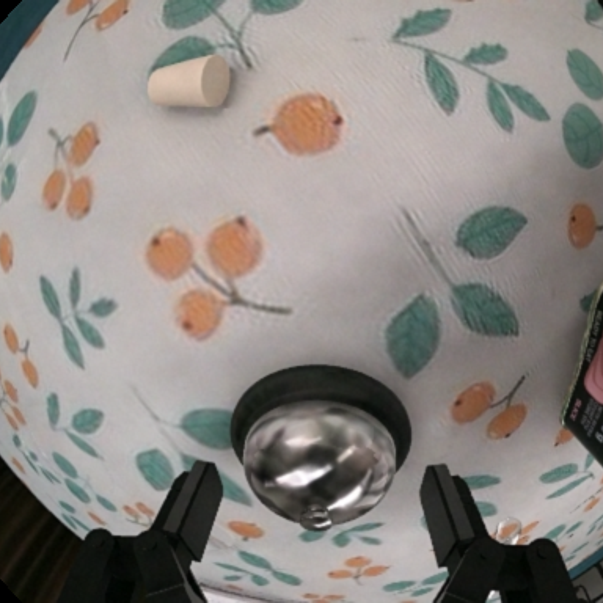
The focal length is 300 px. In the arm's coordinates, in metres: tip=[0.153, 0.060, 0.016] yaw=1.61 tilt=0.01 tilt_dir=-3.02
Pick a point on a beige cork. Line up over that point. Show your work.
Beige cork: at (190, 90)
Spot straight below the gripper: (321, 458)
Offset right in the image ≈ -0.041 m
Offset up in the image ≈ 0.144 m
Image right, in the arm's axes = (cos(yaw), sin(yaw)) = (cos(1.61), sin(1.61)) = (-0.039, 0.999)
Image up, in the arm's axes = (-sin(yaw), cos(yaw)) = (-0.999, -0.039)
Move = offset right * image right + offset up * image up = -0.041 * (-0.039, 0.999) + 0.144 * (-0.999, -0.039) = (-0.142, -0.047) m
New position = tip + move = (0.153, 0.060) + (-0.142, -0.047) = (0.011, 0.013) m
Distance to move = sqrt((-0.142)^2 + (-0.047)^2) = 0.150 m
Lined up before the move (within 0.02 m)? 0.150 >= 0.02, so no
